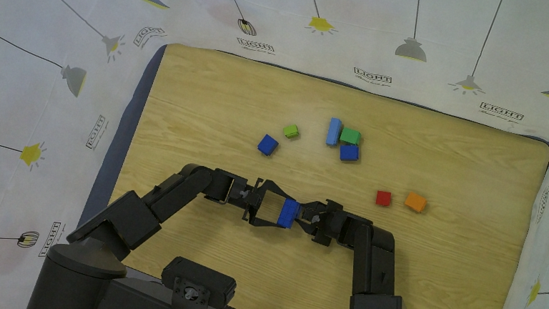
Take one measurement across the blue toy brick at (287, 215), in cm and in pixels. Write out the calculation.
Actual size ≈ 6.4 cm
Edges: (283, 226), (293, 200)
Apparent size = √((293 - 283)² + (226 - 200)²) = 28 px
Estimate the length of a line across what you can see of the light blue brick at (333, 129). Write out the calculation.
Actual size ≈ 6.7 cm
Edges: (330, 145), (337, 118)
Apparent size = √((337 - 330)² + (145 - 118)²) = 28 px
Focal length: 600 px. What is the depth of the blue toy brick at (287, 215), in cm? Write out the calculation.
Distance from the camera = focal length × actual size / apparent size = 600 × 6.4 / 28 = 137.1 cm
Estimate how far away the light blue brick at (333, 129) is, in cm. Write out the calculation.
Distance from the camera = focal length × actual size / apparent size = 600 × 6.7 / 28 = 143.6 cm
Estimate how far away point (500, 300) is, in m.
1.330
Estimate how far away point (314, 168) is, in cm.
146.2
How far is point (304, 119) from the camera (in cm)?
148.8
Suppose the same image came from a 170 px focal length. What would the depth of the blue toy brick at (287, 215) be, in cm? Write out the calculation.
Distance from the camera = focal length × actual size / apparent size = 170 × 6.4 / 28 = 38.9 cm
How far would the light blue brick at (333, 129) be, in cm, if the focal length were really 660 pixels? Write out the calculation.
Distance from the camera = focal length × actual size / apparent size = 660 × 6.7 / 28 = 157.9 cm
